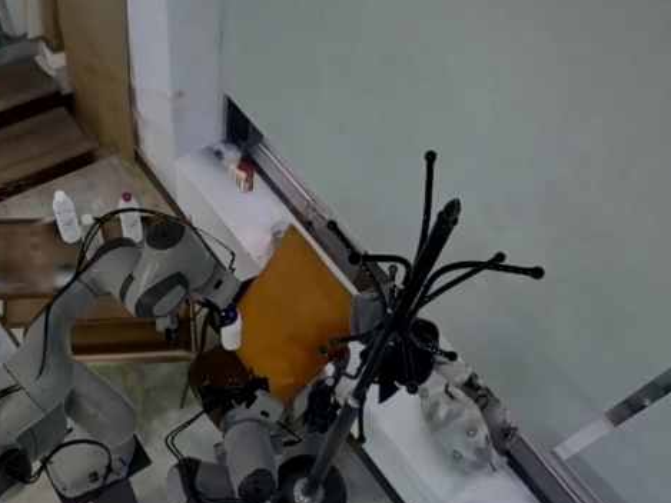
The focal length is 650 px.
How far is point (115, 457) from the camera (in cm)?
160.4
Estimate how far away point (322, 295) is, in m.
2.03
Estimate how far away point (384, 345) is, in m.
1.37
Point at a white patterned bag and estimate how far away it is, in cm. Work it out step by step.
Position in the image: (461, 426)
Edge pixels: (426, 424), (483, 418)
Size in the image = sqrt((483 - 426)^2 + (424 - 418)^2) = 57 px
True size: about 18.9 cm
Distance from the camera = focal length * true size / size in the image = 650 * 18.9 / 57 = 215.5 cm
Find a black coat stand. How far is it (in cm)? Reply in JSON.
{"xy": [299, 492], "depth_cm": 244.0}
